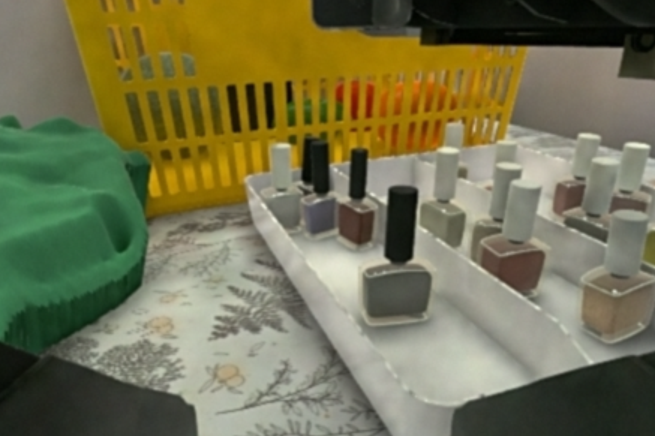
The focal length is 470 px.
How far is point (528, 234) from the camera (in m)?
0.255
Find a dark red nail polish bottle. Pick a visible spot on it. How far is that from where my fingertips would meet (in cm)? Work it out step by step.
Where the fingertips would meet: at (322, 388), depth ≈ 9.1 cm
Dark red nail polish bottle: at (352, 222), depth ≈ 32.3 cm
Ahead = object depth - fingertip depth = 32.3 - 9.1 = 23.2 cm
Right of the fingertips ≈ 2.7 cm
Down from the fingertips ≈ -2.9 cm
Straight-line distance = √(ahead² + right² + down²) = √(23.2² + 2.7² + (-2.9)²) = 23.5 cm
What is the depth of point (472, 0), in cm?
13.8
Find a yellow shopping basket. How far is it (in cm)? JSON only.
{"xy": [240, 23], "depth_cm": 36.1}
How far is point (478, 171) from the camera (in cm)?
45.6
